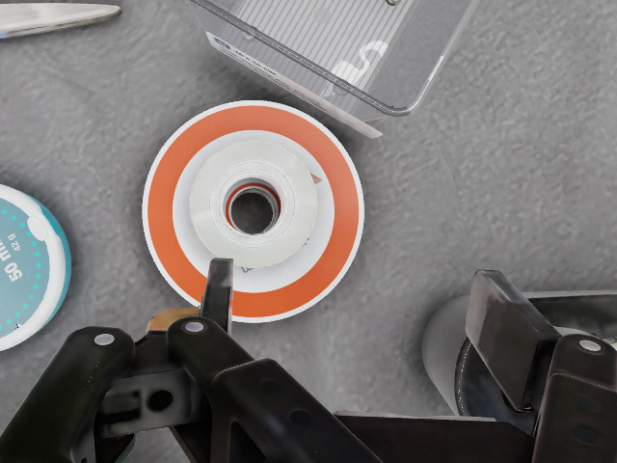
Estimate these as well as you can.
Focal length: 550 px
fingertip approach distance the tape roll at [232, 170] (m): 0.06
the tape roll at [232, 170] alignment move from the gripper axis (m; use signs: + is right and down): [-0.04, -0.02]
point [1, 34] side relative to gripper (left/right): left
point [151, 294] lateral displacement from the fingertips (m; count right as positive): -0.08
